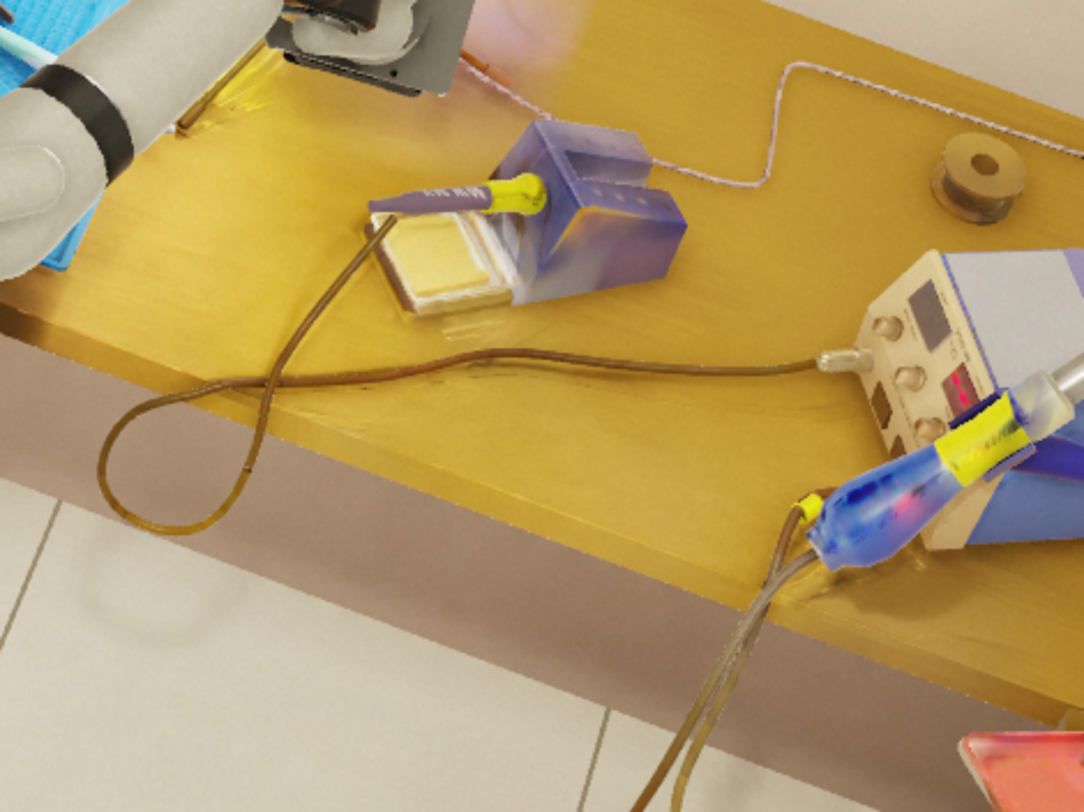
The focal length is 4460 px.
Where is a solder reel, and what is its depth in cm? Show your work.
Position in the image: (969, 160)
Edge pixels: (941, 159), (1012, 197)
Apparent span = √((1012 - 941)² + (197 - 159)²) = 81 px
Real span ≈ 4.8 cm
Distance from the camera = focal length · real span / apparent span = 4460 · 4.8 / 81 = 264.3 cm
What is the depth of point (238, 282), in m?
2.543
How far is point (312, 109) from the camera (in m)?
2.646
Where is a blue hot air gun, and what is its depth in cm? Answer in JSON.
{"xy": [902, 510], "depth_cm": 240.7}
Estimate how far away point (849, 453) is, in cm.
255.3
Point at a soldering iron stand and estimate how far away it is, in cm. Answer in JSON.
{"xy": [536, 252], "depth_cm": 255.7}
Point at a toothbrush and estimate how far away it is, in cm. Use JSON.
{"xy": [26, 49], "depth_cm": 260.7}
